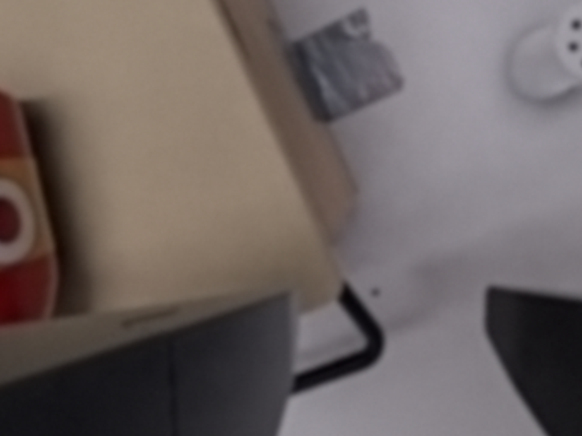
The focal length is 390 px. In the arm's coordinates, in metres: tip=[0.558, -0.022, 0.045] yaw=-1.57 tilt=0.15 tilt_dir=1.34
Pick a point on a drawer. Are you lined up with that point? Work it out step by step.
Drawer: pixel (326, 375)
Going straight down, the gripper lands at: (391, 203)
Offset right in the image ≈ -0.026 m
Offset up in the image ≈ -0.062 m
Image right, in the arm's axes = (cos(yaw), sin(yaw)) = (cos(-1.57), sin(-1.57)) = (0.001, -1.000)
Image up, in the arm's axes = (-sin(yaw), cos(yaw)) = (1.000, 0.001)
Move = offset right * image right + offset up * image up = -0.026 * (0.001, -1.000) + (-0.062) * (1.000, 0.001) = (-0.062, 0.026) m
New position = tip + move = (0.558, -0.022) + (-0.062, 0.026) = (0.496, 0.004) m
Length of the move = sqrt((-0.062)^2 + 0.026^2) = 0.067 m
Lined up (within 0.02 m)? 0.067 >= 0.02, so no
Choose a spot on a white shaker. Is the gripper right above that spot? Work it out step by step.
White shaker: pixel (550, 55)
Going straight down, the gripper lands at: (391, 203)
Offset right in the image ≈ 0.054 m
Offset up in the image ≈ 0.063 m
Image right, in the arm's axes = (cos(yaw), sin(yaw)) = (cos(-1.57), sin(-1.57)) = (0.001, -1.000)
Image up, in the arm's axes = (-sin(yaw), cos(yaw)) = (1.000, 0.001)
Move = offset right * image right + offset up * image up = 0.054 * (0.001, -1.000) + 0.063 * (1.000, 0.001) = (0.063, -0.054) m
New position = tip + move = (0.558, -0.022) + (0.063, -0.054) = (0.621, -0.076) m
Length of the move = sqrt(0.063^2 + (-0.054)^2) = 0.083 m
Lined up (within 0.02 m)? 0.083 >= 0.02, so no
